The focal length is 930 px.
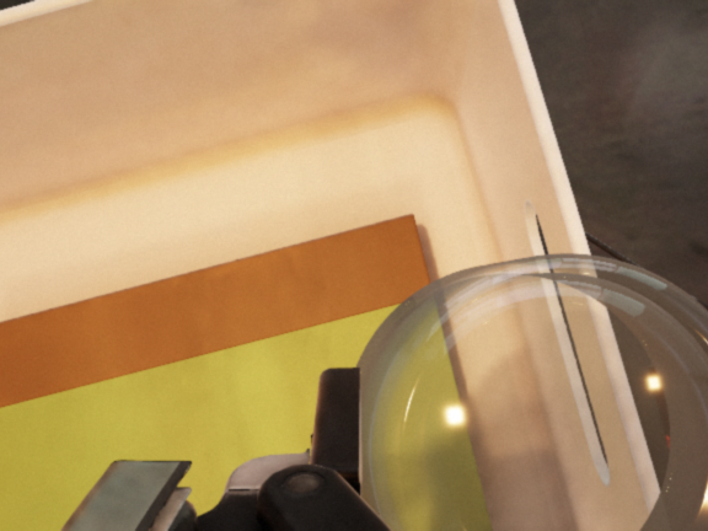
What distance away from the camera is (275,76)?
0.388 meters

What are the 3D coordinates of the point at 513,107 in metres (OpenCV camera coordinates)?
(0.053, -0.053, 0.309)

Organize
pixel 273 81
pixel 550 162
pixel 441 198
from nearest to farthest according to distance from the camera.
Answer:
pixel 550 162 < pixel 273 81 < pixel 441 198

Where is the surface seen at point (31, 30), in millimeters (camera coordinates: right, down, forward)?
(-108, -79, 315)

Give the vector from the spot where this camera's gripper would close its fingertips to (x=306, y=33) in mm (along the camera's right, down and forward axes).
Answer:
(-52, -114, 189)

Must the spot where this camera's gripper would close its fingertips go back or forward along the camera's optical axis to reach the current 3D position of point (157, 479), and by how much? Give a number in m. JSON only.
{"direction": "back", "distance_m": 0.056}

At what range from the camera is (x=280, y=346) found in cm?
39.7

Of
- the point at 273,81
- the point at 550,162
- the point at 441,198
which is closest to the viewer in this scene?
the point at 550,162

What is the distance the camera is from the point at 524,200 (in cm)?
33.0

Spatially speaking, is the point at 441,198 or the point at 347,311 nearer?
the point at 347,311

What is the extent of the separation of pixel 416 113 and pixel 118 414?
193 mm

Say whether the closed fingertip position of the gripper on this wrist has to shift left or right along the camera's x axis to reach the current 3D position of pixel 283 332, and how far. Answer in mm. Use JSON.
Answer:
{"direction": "left", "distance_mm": 64}

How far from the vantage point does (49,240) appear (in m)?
0.455

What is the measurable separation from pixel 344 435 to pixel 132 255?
33.2 centimetres

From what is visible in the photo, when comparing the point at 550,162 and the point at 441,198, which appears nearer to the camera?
the point at 550,162

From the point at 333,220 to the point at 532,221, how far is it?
0.130 metres

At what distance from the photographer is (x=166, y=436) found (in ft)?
1.298

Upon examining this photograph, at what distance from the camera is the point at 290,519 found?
4.39 inches

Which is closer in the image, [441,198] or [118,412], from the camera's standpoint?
[118,412]

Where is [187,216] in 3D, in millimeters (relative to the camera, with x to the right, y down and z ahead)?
(-80, -23, 449)

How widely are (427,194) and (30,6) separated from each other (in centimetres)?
19.9

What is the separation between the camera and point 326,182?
444 mm

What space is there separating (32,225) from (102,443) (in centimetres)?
12.2

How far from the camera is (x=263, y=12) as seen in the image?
338mm

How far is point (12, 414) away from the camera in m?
0.404

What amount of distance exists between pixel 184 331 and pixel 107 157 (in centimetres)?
9.0

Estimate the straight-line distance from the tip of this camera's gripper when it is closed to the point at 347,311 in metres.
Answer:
0.229
